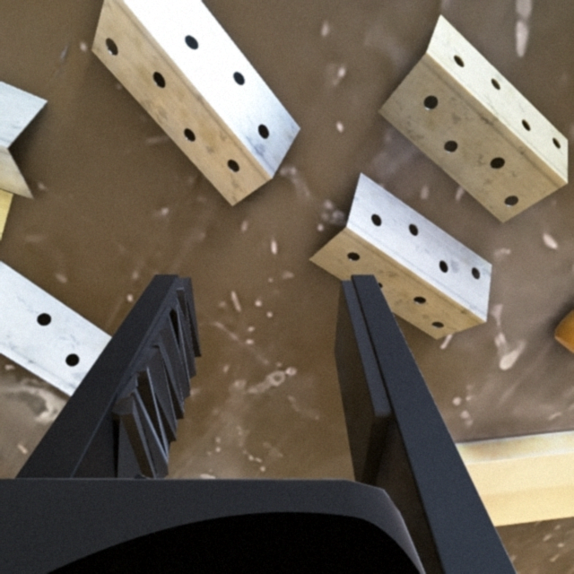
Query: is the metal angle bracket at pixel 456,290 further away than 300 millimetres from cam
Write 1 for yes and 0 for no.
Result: 0
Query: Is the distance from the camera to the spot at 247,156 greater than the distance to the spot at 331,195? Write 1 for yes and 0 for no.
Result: 0
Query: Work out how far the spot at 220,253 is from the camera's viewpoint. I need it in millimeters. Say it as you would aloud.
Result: One hundred seventy millimetres.
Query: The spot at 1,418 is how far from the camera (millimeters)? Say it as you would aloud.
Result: One hundred eighty-eight millimetres.
